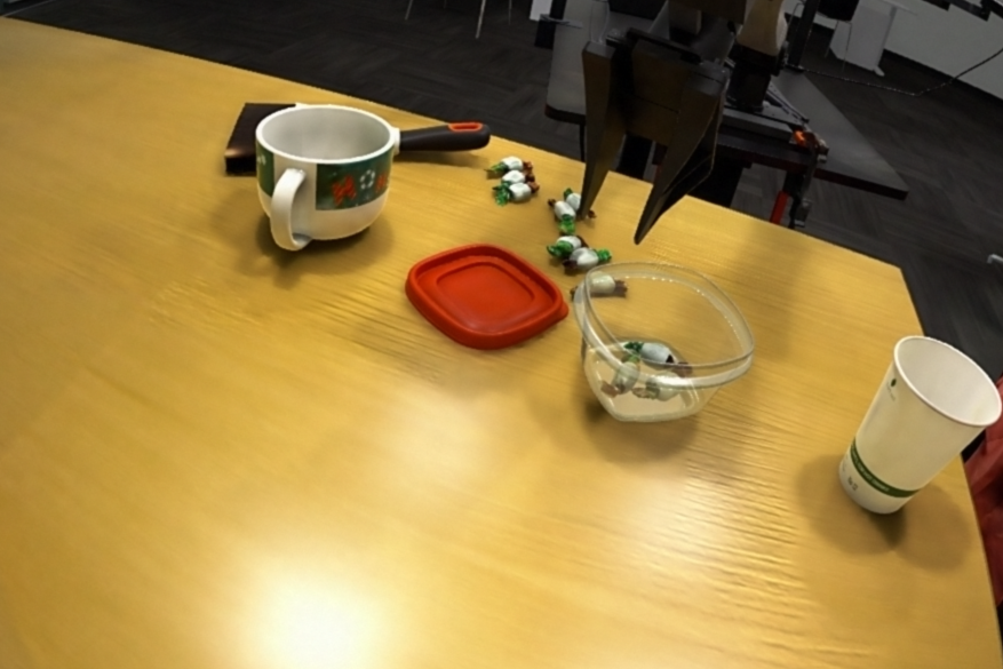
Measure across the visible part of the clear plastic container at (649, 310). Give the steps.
True size ≈ 11.8 cm
Edges: (581, 352), (746, 322)
Size in pixels = sqrt((746 - 581)^2 + (352 - 322)^2) = 168 px
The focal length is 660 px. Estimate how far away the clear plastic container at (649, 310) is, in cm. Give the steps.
Depth = focal length * true size / size in pixels = 660 * 11.8 / 168 = 46.4 cm
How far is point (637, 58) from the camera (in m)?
0.389
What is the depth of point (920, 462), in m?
0.358
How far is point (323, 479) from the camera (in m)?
0.358
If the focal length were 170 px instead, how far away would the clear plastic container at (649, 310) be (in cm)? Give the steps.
Depth = focal length * true size / size in pixels = 170 * 11.8 / 168 = 11.9 cm
